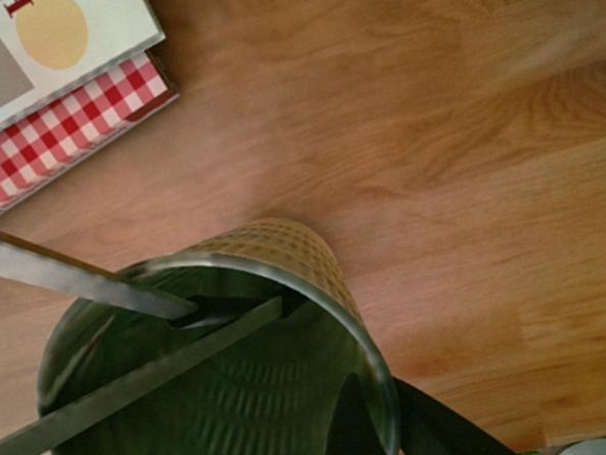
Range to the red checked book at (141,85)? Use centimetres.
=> I'd estimate 21.3 cm.
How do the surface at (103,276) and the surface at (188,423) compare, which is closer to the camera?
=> The surface at (103,276), by the look of it.
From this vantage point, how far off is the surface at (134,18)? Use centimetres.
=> The camera is 19.4 cm from the surface at (134,18).
